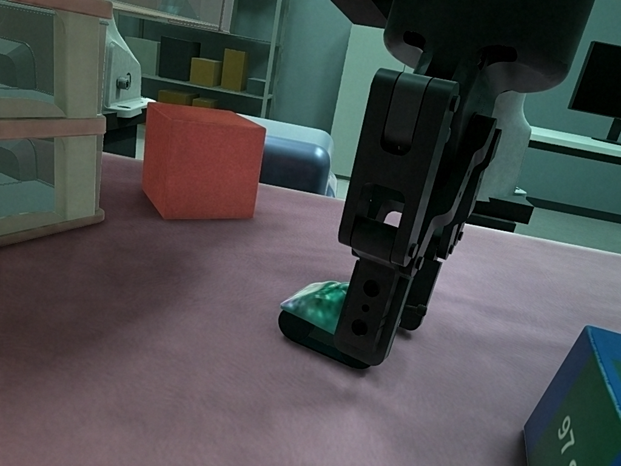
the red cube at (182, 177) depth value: 12.8 in
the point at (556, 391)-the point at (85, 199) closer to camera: the point at (556, 391)
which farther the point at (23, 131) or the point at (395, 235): the point at (23, 131)
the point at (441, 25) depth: 6.5 in
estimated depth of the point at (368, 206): 6.5 in
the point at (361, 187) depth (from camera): 6.0 in
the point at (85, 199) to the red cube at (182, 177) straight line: 2.5 in
